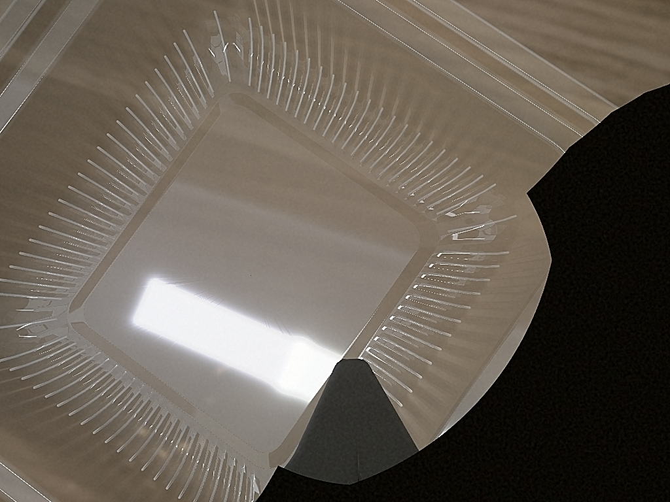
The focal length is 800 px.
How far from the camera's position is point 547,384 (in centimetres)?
1.8

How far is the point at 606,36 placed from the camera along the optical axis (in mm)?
195

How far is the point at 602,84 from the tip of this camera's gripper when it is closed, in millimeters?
109

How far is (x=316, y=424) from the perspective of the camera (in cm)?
10.2

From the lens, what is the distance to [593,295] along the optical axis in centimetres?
1.8

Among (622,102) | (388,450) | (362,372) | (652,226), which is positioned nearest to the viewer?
(652,226)

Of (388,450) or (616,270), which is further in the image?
(388,450)

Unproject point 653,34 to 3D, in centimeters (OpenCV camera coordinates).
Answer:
(7.7, -5.3, 19.4)

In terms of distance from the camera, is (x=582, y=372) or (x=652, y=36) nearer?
(x=582, y=372)

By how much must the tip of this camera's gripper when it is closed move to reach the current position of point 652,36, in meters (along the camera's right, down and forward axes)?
(0.074, -0.074, 0.064)

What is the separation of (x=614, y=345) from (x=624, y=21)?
0.20 metres

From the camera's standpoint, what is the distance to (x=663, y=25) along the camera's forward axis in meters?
0.19

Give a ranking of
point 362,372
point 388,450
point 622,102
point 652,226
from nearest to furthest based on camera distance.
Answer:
point 652,226 < point 388,450 < point 362,372 < point 622,102

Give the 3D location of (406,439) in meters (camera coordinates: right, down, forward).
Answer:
(0.009, 0.023, 0.098)

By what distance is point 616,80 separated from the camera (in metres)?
0.19

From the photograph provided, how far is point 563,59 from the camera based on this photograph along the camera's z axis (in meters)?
0.20

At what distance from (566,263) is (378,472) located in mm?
76

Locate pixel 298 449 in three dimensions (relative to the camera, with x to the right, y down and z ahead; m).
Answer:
(-0.004, 0.024, 0.096)

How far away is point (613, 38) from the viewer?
19.5cm

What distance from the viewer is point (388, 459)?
0.303 ft

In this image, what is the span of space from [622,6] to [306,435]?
0.15 m

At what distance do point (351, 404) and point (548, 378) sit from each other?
0.09 metres

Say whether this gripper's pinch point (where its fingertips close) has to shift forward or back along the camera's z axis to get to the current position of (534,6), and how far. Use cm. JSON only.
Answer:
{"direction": "forward", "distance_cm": 6.6}
